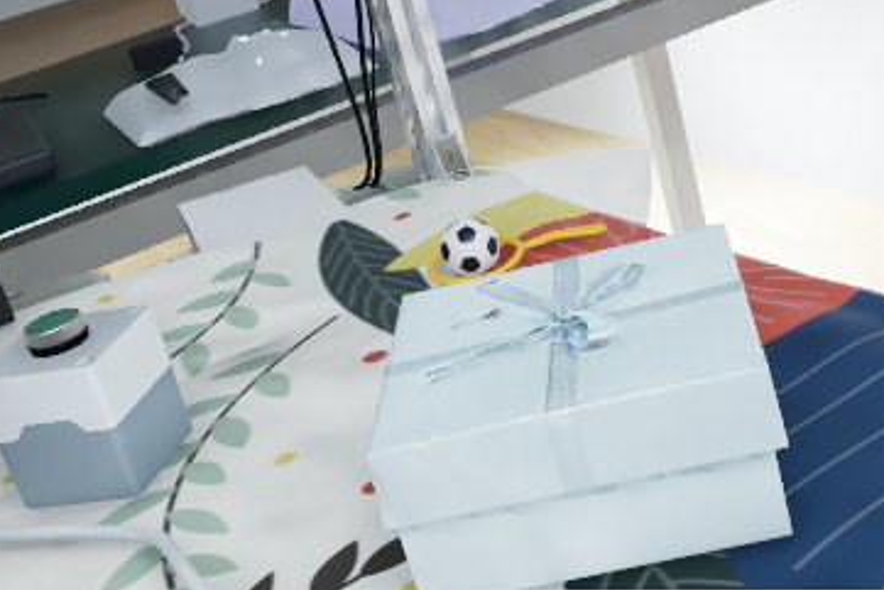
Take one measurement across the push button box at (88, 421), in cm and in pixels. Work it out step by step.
Actual size ≈ 9.6 cm
Edge pixels: (49, 313), (117, 499)
Size in the image = √((117 − 49)² + (499 − 313)²) = 198 px
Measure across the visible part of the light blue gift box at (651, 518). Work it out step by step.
Actual size ≈ 14.3 cm
Edge pixels: (411, 568), (783, 492)
Size in the image = √((783 − 411)² + (568 − 492)²) = 380 px
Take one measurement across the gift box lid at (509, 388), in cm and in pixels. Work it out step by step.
Actual size ≈ 14.8 cm
Edge pixels: (374, 419), (756, 334)
Size in the image = √((756 − 374)² + (419 − 334)²) = 391 px
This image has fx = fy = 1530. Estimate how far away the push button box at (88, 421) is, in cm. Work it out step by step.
Distance = focal length × actual size ÷ size in the image = 1530 × 9.6 ÷ 198 = 74.2 cm
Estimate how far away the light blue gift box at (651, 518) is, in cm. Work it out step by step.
Distance = focal length × actual size ÷ size in the image = 1530 × 14.3 ÷ 380 = 57.6 cm
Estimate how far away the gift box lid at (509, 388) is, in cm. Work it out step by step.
Distance = focal length × actual size ÷ size in the image = 1530 × 14.8 ÷ 391 = 57.9 cm
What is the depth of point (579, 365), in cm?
58.4
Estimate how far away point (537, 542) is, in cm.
57.5
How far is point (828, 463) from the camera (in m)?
0.614
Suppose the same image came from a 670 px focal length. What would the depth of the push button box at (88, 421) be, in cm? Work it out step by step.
Distance = focal length × actual size ÷ size in the image = 670 × 9.6 ÷ 198 = 32.5 cm
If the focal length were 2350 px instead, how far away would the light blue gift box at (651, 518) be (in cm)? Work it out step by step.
Distance = focal length × actual size ÷ size in the image = 2350 × 14.3 ÷ 380 = 88.4 cm
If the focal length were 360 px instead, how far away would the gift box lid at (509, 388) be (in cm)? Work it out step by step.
Distance = focal length × actual size ÷ size in the image = 360 × 14.8 ÷ 391 = 13.6 cm
